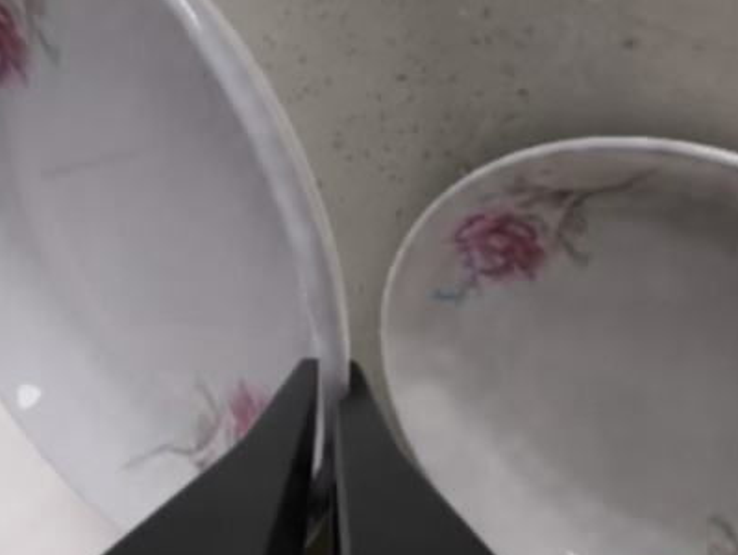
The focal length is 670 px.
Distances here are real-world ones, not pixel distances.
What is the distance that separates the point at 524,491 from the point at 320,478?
0.136 metres

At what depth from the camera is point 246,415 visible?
0.498ft

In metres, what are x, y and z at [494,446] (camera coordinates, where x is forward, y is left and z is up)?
(0.225, -0.041, -0.055)

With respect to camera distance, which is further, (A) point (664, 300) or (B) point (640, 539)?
(B) point (640, 539)

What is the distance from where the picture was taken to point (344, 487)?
0.245 ft

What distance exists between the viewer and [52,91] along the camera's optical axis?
0.148 metres

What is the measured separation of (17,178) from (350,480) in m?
0.143

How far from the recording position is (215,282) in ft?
0.459

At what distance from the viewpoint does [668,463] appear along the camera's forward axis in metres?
0.192

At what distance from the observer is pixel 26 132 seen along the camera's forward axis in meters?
0.162

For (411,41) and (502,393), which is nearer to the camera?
(411,41)

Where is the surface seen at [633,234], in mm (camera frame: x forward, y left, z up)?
(168, -67, 11)

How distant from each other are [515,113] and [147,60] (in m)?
0.101

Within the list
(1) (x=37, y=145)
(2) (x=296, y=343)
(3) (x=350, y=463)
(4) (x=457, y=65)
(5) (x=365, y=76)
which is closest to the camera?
(3) (x=350, y=463)

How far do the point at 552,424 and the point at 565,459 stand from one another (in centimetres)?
1.2

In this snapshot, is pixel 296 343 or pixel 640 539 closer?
pixel 296 343

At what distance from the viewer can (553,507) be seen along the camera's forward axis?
0.724 ft

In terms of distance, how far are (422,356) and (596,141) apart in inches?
3.83

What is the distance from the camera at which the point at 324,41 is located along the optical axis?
20.9 cm

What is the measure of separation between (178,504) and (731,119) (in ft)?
0.470

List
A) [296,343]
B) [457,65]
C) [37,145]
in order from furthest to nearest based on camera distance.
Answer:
1. [457,65]
2. [37,145]
3. [296,343]

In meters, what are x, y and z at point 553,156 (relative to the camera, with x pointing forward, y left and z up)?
(0.151, -0.042, 0.028)

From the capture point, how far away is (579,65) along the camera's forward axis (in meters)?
0.165
